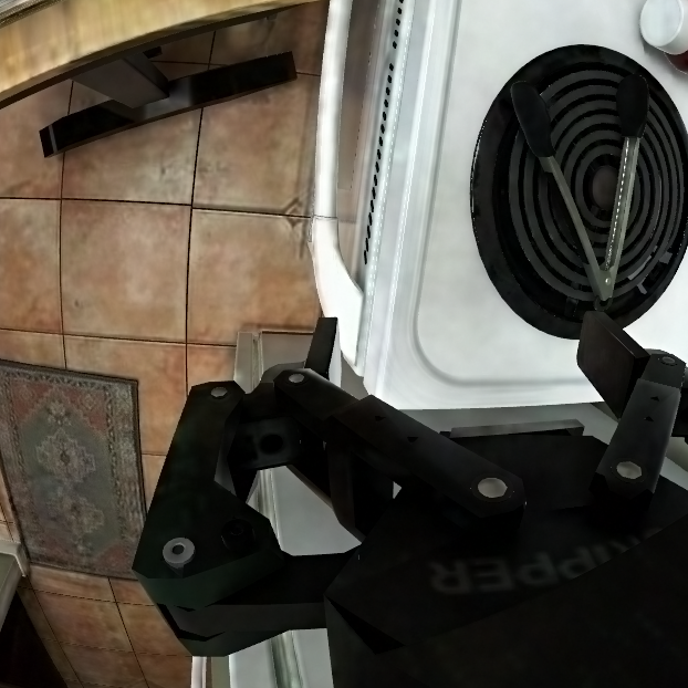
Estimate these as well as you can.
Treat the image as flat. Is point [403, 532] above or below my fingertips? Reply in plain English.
In the image, point [403, 532] is below the fingertips.
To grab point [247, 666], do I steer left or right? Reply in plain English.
Left for point [247, 666].
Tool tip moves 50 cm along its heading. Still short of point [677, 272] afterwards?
no
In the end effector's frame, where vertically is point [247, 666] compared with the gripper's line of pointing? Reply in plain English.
Approximately 31.9 cm down.
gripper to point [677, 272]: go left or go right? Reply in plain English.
Right, I think.
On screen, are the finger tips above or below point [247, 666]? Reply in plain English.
In the image, the finger tips are above point [247, 666].
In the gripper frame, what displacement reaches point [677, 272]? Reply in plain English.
You'd move 26.0 cm right, 5.2 cm down and 21.5 cm forward.
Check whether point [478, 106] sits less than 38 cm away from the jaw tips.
yes
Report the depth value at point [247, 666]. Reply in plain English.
Point [247, 666] sits about 29.8 cm away.
